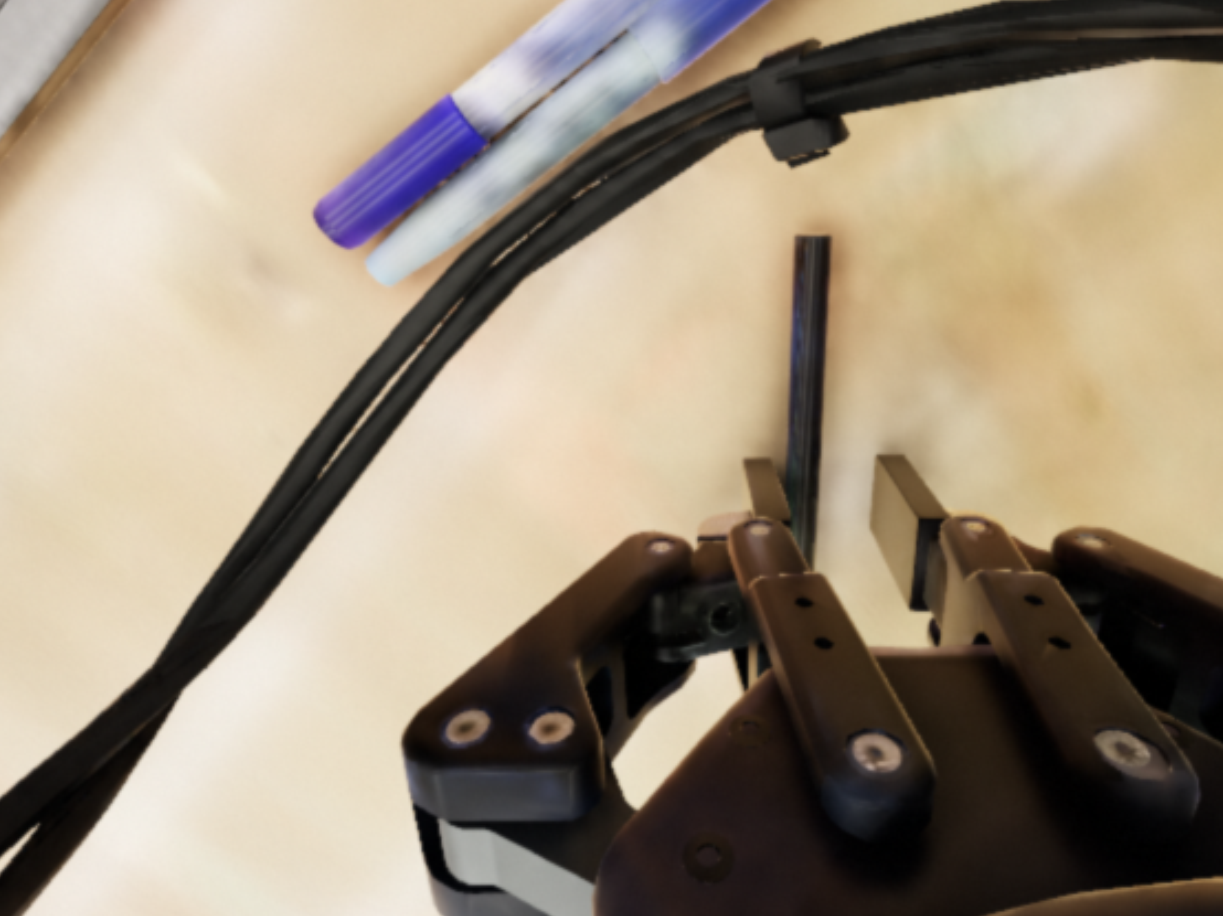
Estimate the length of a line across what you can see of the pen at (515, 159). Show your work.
True span ≈ 7.4 cm
Edge pixels: (371, 275), (646, 55)
Span in the image = √((646 − 371)² + (275 − 55)²) = 352 px
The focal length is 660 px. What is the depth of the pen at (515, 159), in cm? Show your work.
Depth = focal length × true span / span in the image = 660 × 7.4 / 352 = 13.9 cm
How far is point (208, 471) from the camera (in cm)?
16.8
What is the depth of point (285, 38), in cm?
13.7
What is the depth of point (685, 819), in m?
0.069
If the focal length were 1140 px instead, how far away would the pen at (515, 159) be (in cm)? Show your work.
Depth = focal length × true span / span in the image = 1140 × 7.4 / 352 = 24.0 cm
